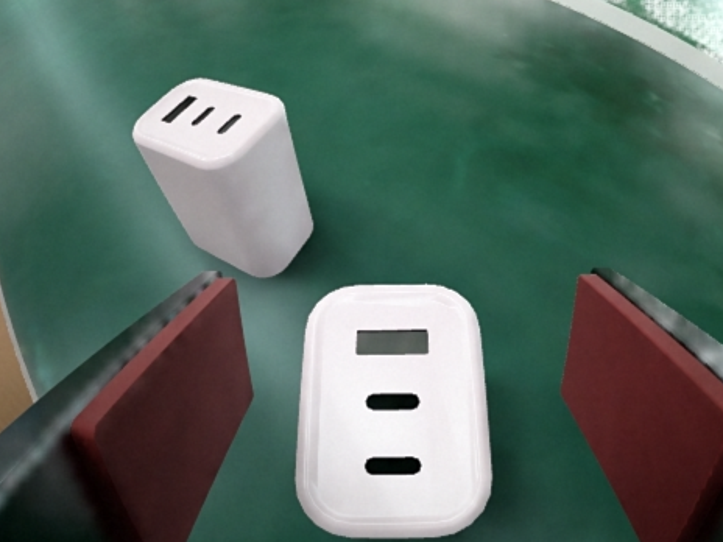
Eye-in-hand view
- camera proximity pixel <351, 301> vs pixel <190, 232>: Pixel <351, 301>.
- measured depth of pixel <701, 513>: 1.2 inches.
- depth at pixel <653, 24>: 9.2 inches.
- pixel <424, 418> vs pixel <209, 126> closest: Pixel <424, 418>.
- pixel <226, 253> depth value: 5.5 inches.
